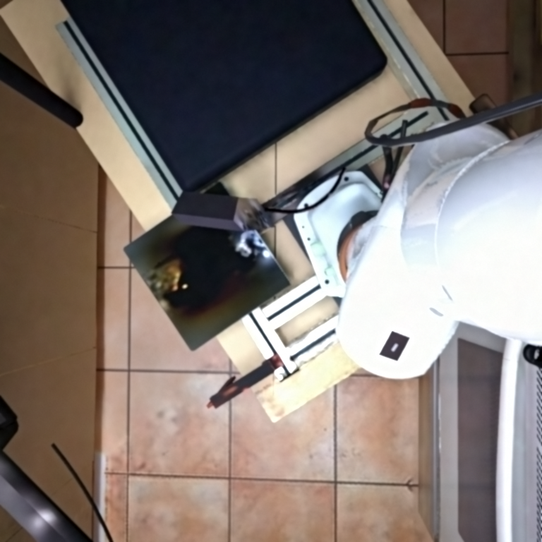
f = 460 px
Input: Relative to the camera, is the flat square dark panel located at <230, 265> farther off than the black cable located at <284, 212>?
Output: Yes.
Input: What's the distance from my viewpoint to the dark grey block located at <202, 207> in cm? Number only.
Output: 65.3
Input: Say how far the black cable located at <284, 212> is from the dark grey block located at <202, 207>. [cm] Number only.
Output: 12.0
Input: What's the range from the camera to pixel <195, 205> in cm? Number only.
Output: 66.1
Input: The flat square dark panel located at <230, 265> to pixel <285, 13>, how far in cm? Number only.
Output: 41.2
